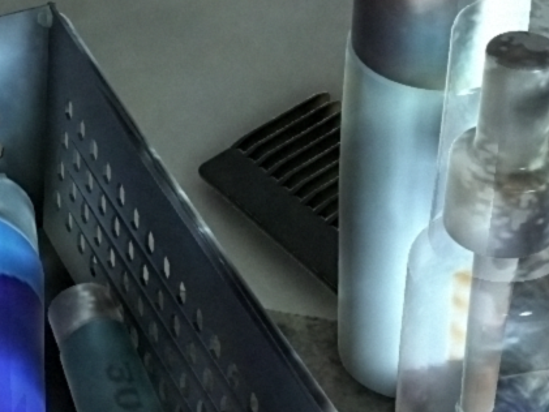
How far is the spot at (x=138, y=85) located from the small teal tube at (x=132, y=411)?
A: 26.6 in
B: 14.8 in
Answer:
B
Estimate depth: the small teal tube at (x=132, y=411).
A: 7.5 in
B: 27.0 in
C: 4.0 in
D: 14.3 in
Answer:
D
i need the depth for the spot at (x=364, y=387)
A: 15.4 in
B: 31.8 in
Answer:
A
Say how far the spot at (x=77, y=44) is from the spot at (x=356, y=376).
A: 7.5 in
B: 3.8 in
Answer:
B
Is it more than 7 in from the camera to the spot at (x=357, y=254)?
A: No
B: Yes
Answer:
B
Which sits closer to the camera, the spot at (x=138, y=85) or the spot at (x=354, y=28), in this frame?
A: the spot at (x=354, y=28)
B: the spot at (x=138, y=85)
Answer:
A
